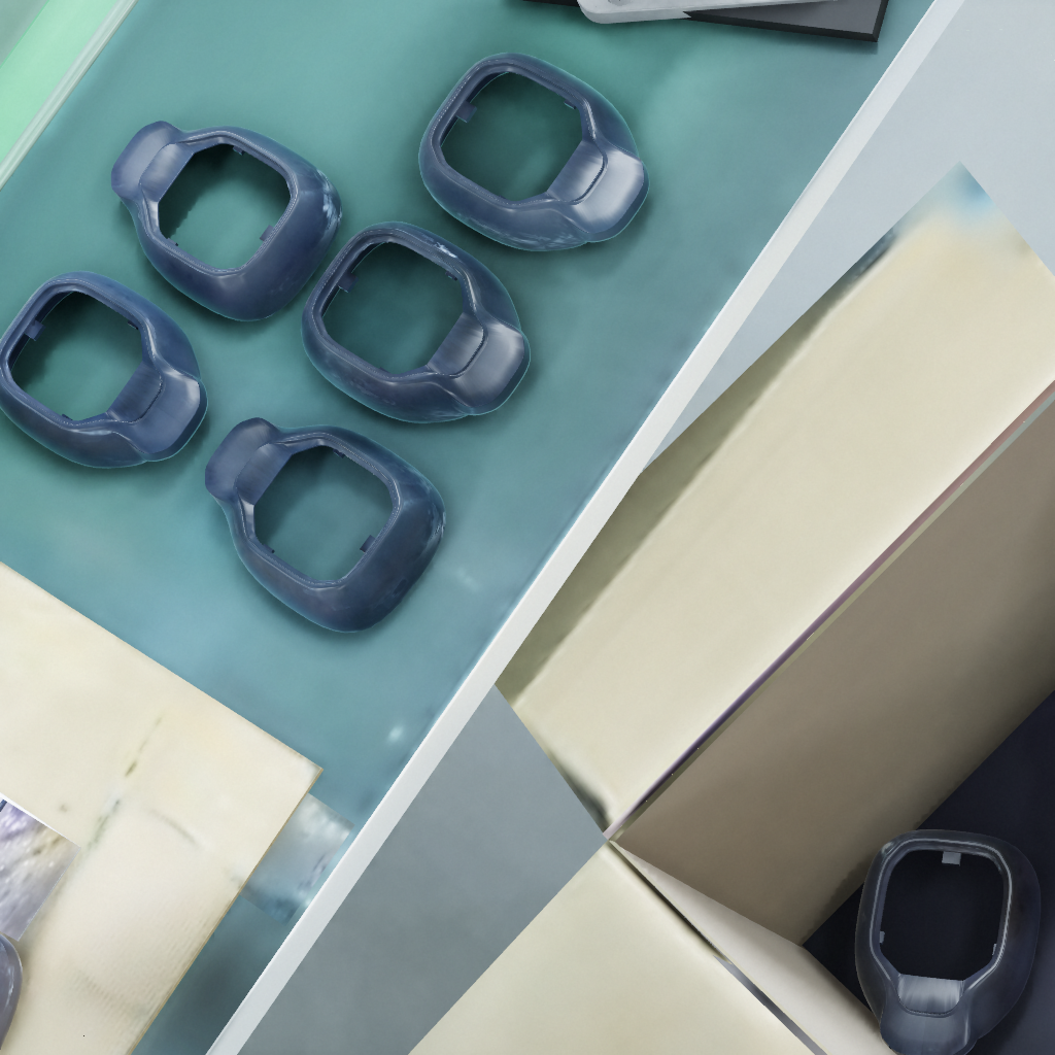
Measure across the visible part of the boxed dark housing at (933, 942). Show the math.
True span ≈ 9.0 cm
Opposite edges: (855, 942), (1037, 942)
Span in the image = 1037 - 855 = 182 px
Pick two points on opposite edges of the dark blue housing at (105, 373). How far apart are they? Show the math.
True span ≈ 8.9 cm
Opposite edges: (53, 452), (153, 303)
Span in the image = √((153 - 53)² + (452 - 303)²) = 179 px
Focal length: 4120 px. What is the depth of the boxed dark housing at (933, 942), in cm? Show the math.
Distance from the camera = focal length × true span / span in the image = 4120 × 9.0 / 182 = 203.7 cm
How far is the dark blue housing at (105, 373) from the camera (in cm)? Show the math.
Distance from the camera = focal length × true span / span in the image = 4120 × 8.9 / 179 = 204.8 cm
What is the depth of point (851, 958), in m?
2.088
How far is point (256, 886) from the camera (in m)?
1.950
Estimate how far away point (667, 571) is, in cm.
197.4
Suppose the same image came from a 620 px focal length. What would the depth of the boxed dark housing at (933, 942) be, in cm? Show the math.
Distance from the camera = focal length × true span / span in the image = 620 × 9.0 / 182 = 30.7 cm
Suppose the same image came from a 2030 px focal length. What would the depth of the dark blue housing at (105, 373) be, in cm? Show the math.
Distance from the camera = focal length × true span / span in the image = 2030 × 8.9 / 179 = 100.9 cm
